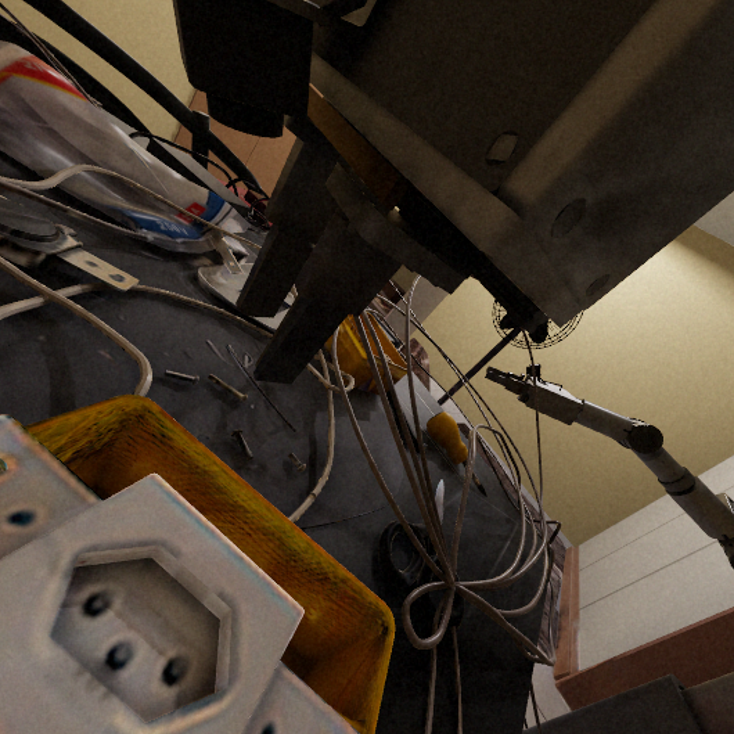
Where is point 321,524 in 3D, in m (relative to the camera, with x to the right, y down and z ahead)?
(-0.021, 0.083, 0.152)

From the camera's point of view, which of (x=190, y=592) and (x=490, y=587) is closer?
(x=190, y=592)

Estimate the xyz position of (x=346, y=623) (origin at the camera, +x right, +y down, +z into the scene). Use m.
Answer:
(-0.005, 0.085, 0.093)

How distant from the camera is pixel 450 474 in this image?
290 millimetres

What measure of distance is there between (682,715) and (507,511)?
20.6 centimetres

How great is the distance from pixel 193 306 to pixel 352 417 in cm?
14.6

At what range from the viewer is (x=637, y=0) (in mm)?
31

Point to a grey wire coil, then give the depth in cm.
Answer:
(477, 601), 14.8 cm

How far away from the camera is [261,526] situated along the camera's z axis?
3.67 inches

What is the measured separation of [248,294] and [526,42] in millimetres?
122

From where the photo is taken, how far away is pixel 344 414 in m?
0.24

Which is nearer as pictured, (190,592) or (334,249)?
(190,592)

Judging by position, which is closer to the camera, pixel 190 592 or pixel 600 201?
pixel 600 201

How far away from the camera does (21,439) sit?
0.07m

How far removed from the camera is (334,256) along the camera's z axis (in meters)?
0.09

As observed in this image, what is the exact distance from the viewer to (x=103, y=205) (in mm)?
222

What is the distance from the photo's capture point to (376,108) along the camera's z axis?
0.06 metres

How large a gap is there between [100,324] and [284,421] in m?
0.10
